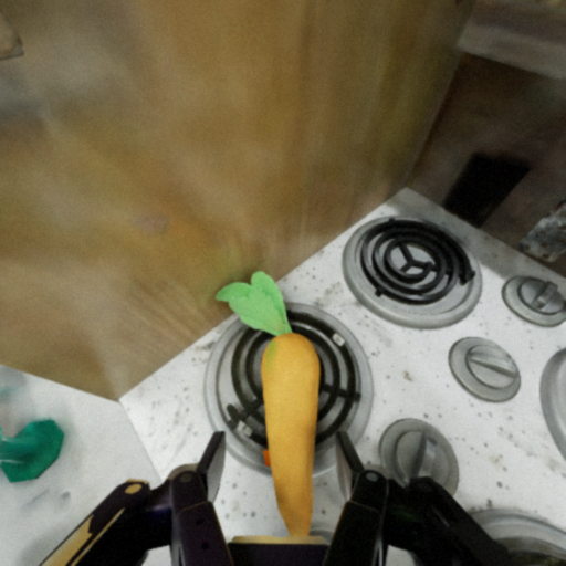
When the carrot plush toy at (x=287, y=360) and pixel (x=493, y=311) are compared by camera distance, the farther is pixel (x=493, y=311).
distance from the carrot plush toy at (x=287, y=360) to the hob knob at (x=501, y=376) is roughly 17 cm
From the viewpoint of this photo, the hob knob at (x=501, y=376) is 21 cm away.
Of the two, pixel (x=391, y=92) and pixel (x=383, y=292), the one nearest the camera is pixel (x=391, y=92).
For pixel (x=17, y=347) versus pixel (x=332, y=212), the deeper object is pixel (x=332, y=212).
The range from the camera to pixel (x=232, y=245) is 19 cm.
